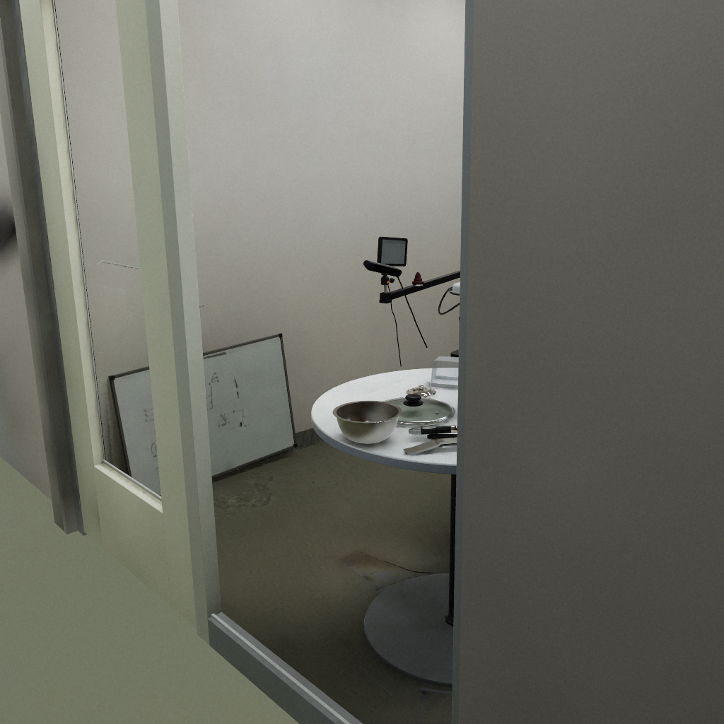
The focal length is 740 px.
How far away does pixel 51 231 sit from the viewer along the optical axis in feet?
8.906

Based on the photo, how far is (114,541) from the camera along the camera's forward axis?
2822mm

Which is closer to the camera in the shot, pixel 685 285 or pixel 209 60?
pixel 685 285

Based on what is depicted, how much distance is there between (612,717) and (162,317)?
61.85 inches

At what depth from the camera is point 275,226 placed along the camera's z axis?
361.9cm

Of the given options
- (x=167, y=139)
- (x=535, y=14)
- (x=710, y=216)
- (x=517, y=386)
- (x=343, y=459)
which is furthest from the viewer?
(x=343, y=459)

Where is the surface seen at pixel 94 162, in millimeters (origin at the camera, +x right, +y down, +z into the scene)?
(-1079, -805, 2974)

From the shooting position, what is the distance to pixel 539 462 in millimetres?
1193

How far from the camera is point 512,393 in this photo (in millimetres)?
1208

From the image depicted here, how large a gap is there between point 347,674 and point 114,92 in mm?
2364

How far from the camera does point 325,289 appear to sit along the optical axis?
3906mm

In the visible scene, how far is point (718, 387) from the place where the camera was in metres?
0.955

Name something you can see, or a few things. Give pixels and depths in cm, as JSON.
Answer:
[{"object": "steel bowl", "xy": [357, 423], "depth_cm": 189.7}]

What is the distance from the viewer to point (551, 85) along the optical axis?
105.4cm

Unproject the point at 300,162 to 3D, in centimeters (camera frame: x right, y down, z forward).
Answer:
(-30.3, -98.6, 365.3)

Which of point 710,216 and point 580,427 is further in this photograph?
point 580,427

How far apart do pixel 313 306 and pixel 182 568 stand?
5.863ft

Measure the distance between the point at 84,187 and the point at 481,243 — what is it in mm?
2258
